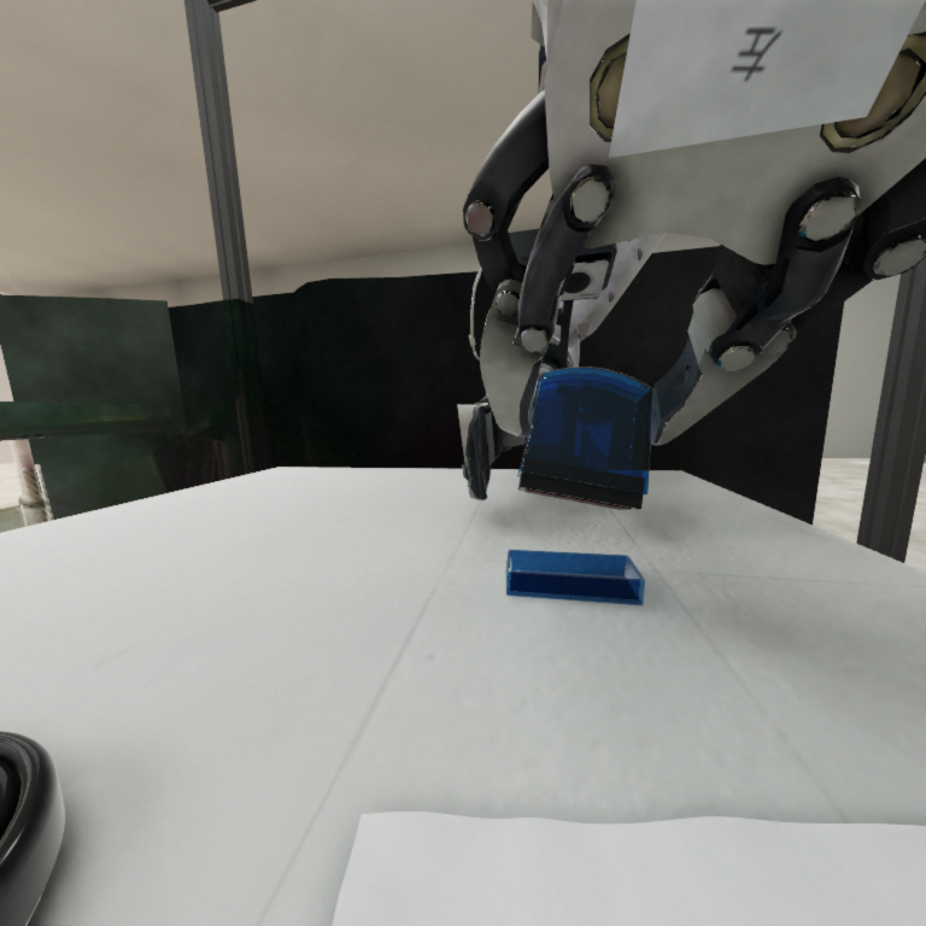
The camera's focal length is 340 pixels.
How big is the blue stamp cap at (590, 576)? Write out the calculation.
Actual size ~ 4.9 cm
Endpoints: (505, 570), (644, 581)
Apparent size = sqrt((644 - 505)**2 + (581 - 570)**2) = 139 px
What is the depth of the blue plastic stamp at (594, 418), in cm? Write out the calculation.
Actual size ~ 5.5 cm
Endpoints: (579, 502), (604, 368)
Apparent size = sqrt((604 - 579)**2 + (502 - 368)**2) = 136 px
Depth = focal length * actual size / apparent size = 340 * 5.5 / 136 = 13.8 cm
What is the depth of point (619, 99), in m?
0.061
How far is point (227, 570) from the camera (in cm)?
15.7
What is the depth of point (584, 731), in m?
0.075
